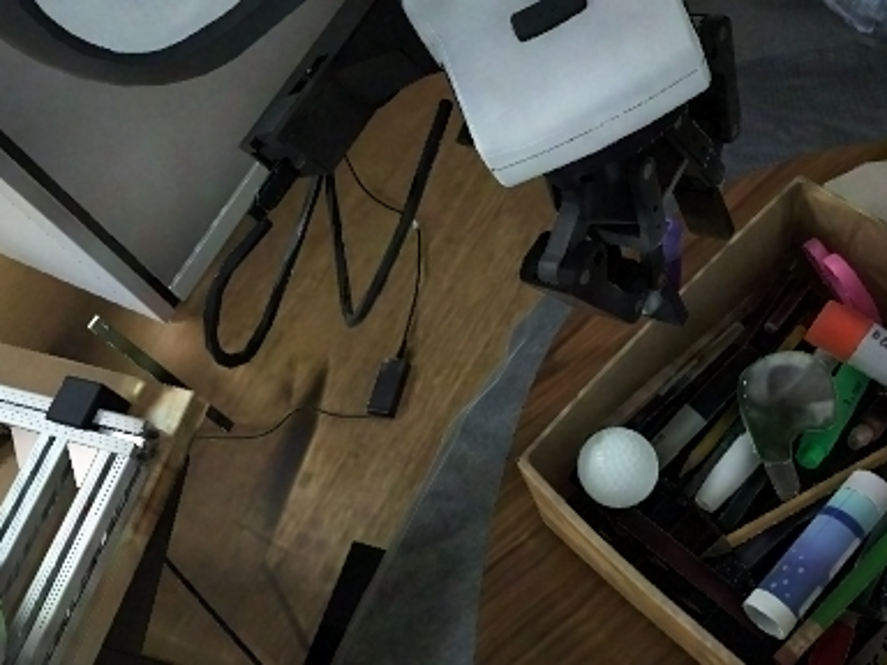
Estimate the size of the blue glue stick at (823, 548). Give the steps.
Physical size ≈ 8.1 cm
Opposite edges: (759, 625), (865, 498)
Size in the image = √((865 − 759)² + (625 − 498)²) = 165 px
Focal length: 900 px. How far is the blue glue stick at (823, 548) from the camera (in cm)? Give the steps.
Depth = focal length × physical size ÷ size in the image = 900 × 8.1 ÷ 165 = 44.2 cm
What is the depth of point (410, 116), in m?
2.036
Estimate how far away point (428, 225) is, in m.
1.872
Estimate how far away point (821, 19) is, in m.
1.268
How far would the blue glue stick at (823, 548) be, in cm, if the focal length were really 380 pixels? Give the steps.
Depth = focal length × physical size ÷ size in the image = 380 × 8.1 ÷ 165 = 18.7 cm
